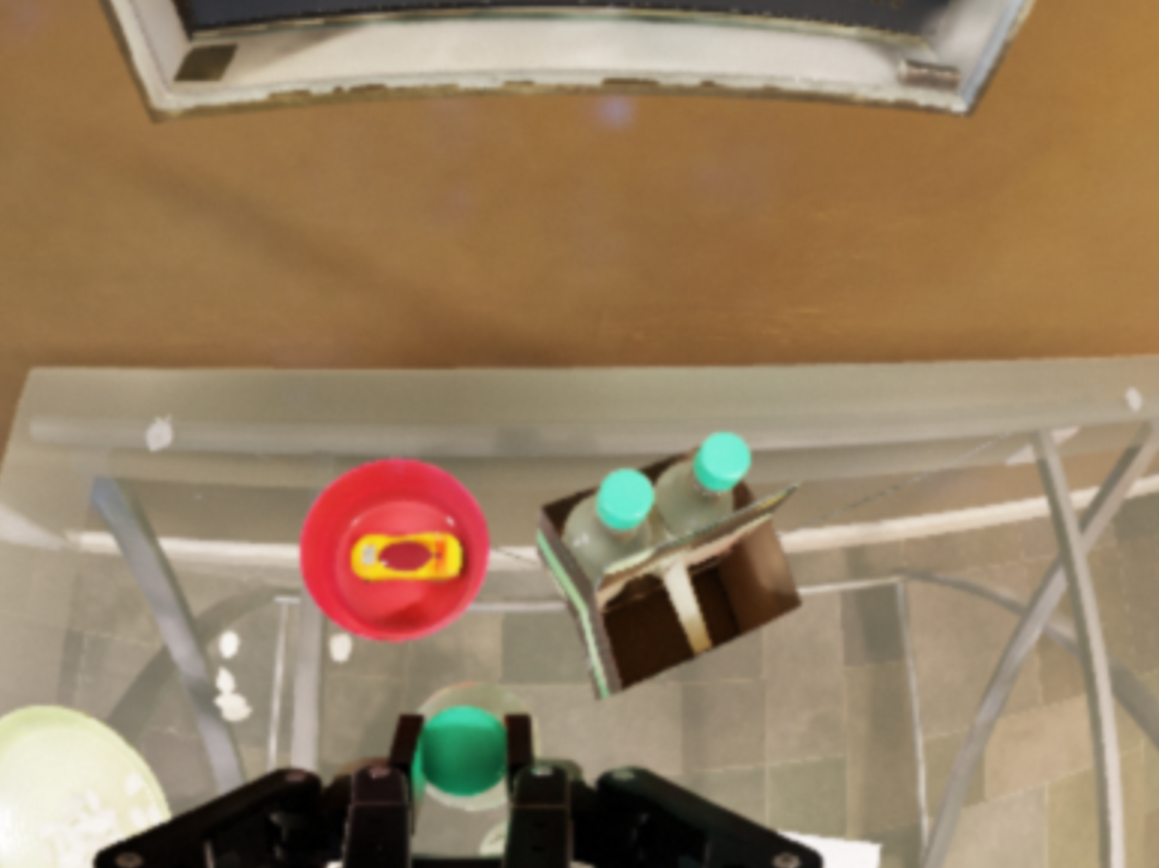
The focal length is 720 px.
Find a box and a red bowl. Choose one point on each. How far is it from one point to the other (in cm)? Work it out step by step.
Box: pixel (665, 608), depth ~ 45.2 cm
Red bowl: pixel (409, 488), depth ~ 48.7 cm
Difference in the image plane ~ 19.0 cm
Depth difference = 48.7 - 45.2 = 3.5 cm
Total distance = sqrt(difference in the image plane**2 + depth difference**2) = sqrt(19.0**2 + 3.5**2) = 19.3 cm
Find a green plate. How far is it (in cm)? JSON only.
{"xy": [19, 761], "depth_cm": 38.7}
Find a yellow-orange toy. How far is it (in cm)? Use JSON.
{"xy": [388, 560], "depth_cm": 45.7}
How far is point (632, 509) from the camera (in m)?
0.322
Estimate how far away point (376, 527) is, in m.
0.488
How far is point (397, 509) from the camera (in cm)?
49.4
